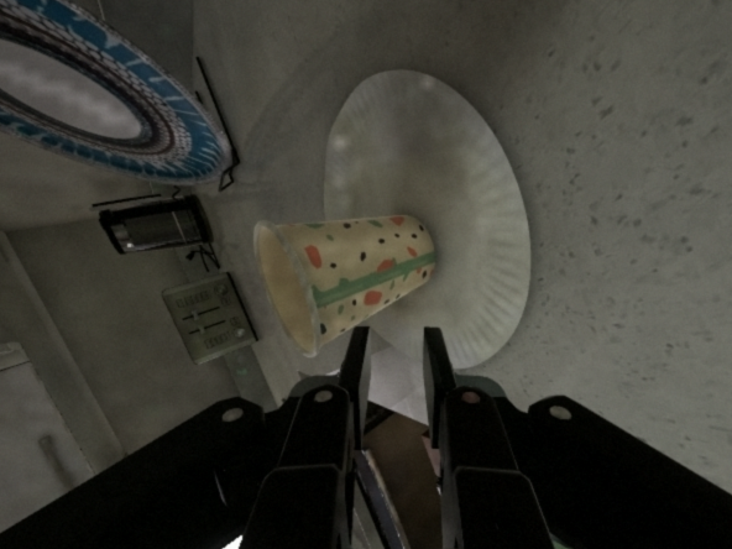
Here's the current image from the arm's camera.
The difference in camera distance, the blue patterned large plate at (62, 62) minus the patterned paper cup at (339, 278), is 266 millimetres.
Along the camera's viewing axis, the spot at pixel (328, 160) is 297 millimetres out.
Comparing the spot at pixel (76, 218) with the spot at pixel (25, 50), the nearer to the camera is the spot at pixel (25, 50).
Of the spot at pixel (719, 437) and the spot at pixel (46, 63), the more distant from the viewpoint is the spot at pixel (46, 63).
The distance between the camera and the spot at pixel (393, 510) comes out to 790 millimetres.
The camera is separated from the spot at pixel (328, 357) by 526 millimetres.
